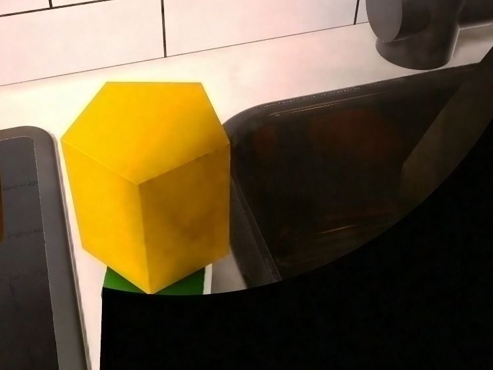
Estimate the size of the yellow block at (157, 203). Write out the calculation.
True size ≈ 5.2 cm
Opposite edges: (133, 81), (173, 282)
Size in the image = √((173 - 133)² + (282 - 81)²) = 205 px
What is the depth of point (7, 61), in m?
0.297
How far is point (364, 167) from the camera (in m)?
0.296
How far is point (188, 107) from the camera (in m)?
0.162
